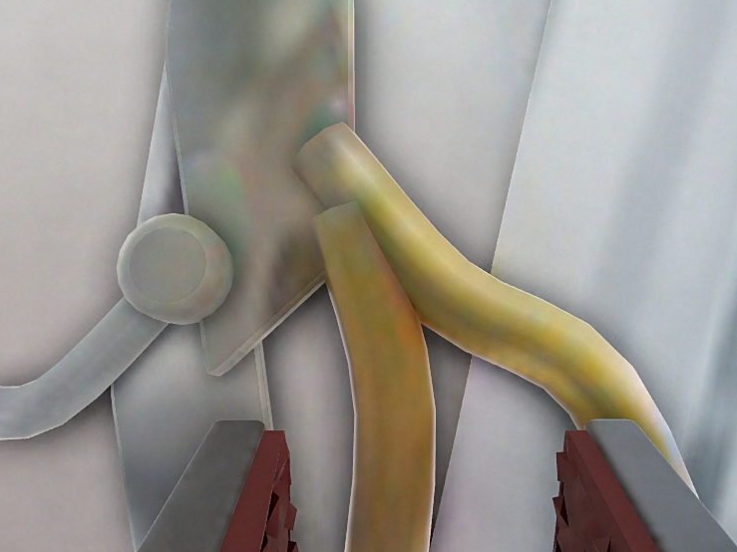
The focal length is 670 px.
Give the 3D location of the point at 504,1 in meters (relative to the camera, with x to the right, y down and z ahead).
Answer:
(0.021, -0.043, 0.107)

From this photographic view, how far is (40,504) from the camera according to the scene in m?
0.095

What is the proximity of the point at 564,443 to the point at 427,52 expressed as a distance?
0.214 feet

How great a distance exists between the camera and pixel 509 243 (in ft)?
0.317

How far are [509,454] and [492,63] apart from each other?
59 millimetres

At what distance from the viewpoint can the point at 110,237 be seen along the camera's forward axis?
102mm

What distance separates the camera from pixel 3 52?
4.21 inches

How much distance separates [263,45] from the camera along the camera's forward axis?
0.097m

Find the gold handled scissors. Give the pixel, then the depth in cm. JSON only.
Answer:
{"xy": [278, 194], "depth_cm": 9.3}

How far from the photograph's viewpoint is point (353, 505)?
8.5 cm

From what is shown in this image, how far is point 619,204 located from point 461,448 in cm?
4.2

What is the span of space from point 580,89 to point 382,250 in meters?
0.040

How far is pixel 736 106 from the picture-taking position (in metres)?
0.100

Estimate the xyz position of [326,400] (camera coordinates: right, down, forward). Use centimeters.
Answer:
(-0.6, 1.8, 9.7)

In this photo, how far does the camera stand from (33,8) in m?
0.108
